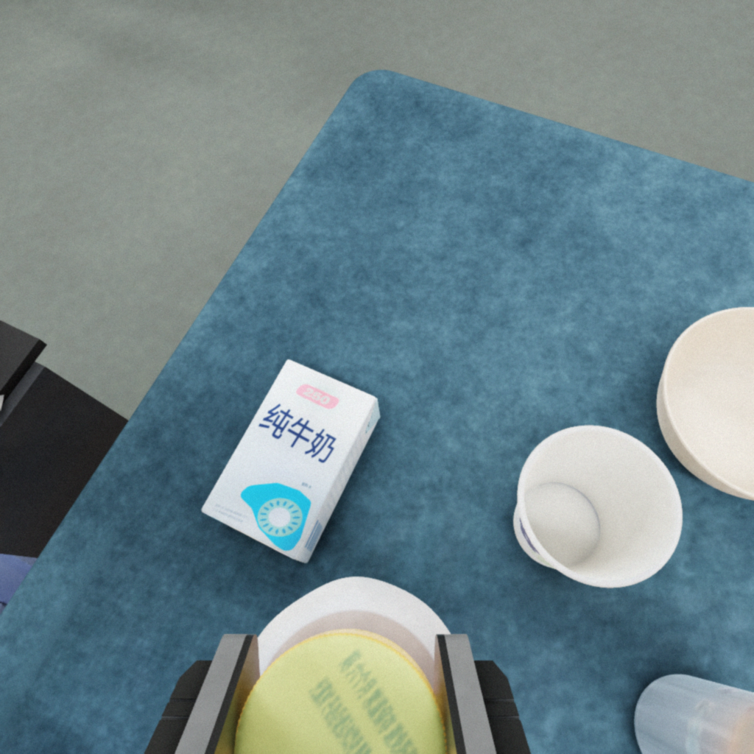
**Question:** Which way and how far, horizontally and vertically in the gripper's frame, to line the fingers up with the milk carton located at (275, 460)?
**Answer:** left 5cm, then down 3cm

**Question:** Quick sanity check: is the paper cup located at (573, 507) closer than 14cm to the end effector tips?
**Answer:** no

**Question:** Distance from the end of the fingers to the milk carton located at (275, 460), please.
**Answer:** 22cm

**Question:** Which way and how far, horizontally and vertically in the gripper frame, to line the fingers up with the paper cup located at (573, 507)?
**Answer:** right 13cm, then down 7cm

